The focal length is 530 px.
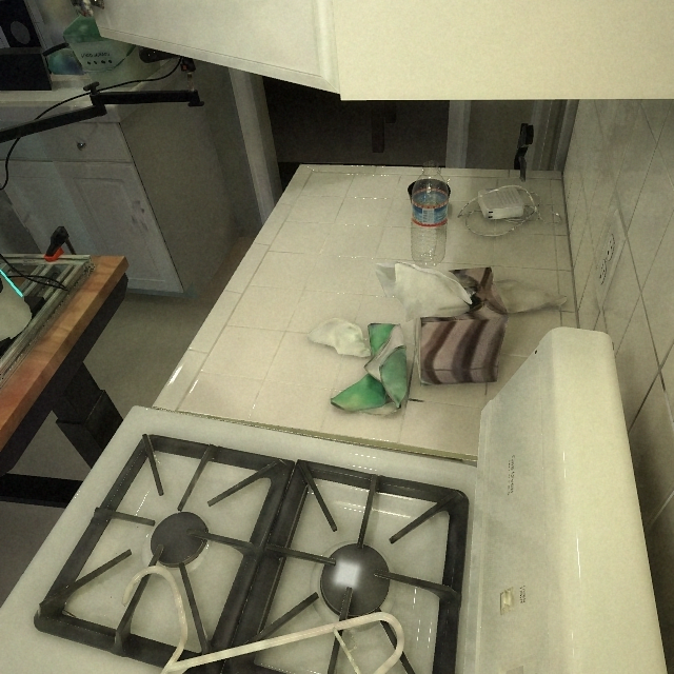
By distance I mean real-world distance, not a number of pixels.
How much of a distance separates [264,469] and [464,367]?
312 millimetres

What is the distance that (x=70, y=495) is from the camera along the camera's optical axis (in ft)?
5.214

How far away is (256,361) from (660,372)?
0.564 metres

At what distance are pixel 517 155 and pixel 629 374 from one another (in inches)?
31.80

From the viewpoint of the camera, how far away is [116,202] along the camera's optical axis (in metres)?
2.048

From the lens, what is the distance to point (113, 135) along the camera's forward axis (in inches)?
72.27

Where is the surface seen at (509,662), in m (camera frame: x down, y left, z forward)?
(0.227, -0.120, 0.367)

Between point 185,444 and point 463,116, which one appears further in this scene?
point 463,116

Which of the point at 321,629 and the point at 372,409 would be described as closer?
the point at 321,629

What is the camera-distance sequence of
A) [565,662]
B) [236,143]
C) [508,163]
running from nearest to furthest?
[565,662], [508,163], [236,143]

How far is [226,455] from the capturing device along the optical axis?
72.4 cm

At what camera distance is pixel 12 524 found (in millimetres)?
1707

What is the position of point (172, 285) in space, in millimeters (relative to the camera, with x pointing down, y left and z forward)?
(-224, 723, 2306)

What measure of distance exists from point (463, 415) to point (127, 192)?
173.0 centimetres

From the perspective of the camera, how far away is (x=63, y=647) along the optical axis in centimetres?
57.2

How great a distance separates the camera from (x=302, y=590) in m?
0.613

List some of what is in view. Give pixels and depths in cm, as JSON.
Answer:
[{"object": "stove grate", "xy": [127, 640], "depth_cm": 56.4}, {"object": "crumpled white cloth", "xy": [331, 331], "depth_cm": 84.9}, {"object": "striped box", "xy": [457, 338], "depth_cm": 70.8}, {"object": "crumpled white sheet", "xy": [448, 293], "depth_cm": 66.9}, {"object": "white clothes hanger", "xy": [179, 666], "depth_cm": 52.0}, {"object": "clear plastic water bottle", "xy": [430, 195], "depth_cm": 86.9}]

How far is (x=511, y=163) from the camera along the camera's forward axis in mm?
2182
